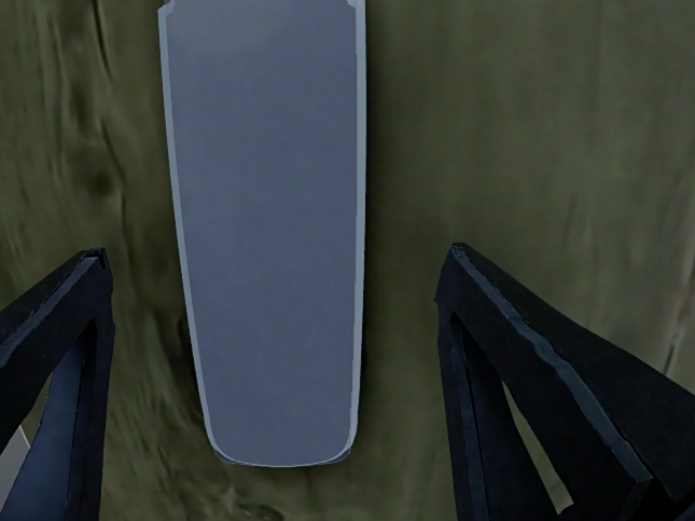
**Question:** What's the camera's distance to the grey-purple elongated slab near (266, 28)? Roughly is fine.
**Answer:** Approx. 10 centimeters.

**Question:** What is the depth value of the surface at (530, 38)? Roughly is fine.
**Answer:** Approx. 12 centimeters.

**Question:** Need depth of the surface at (522, 71) from the camera. Roughly is fine.
**Answer:** Approx. 13 centimeters.

**Question:** In this picture, how far from the camera is the surface at (63, 140)? Roughly is fine.
**Answer:** Approx. 12 centimeters.

**Question:** Find the distance between the surface at (394, 139) and the camera. Roughly is fine.
**Answer:** Approx. 13 centimeters.

**Question:** need distance the grey-purple elongated slab near (266, 28) to the surface at (522, 71)
Roughly is fine.
**Answer:** Approx. 7 centimeters.

**Question:** The surface at (525, 163) and the surface at (63, 140): distance? Roughly is fine.
**Answer:** Approx. 12 centimeters.

**Question:** From the camera, how far is the surface at (583, 68)? Roughly is fine.
**Answer:** Approx. 13 centimeters.

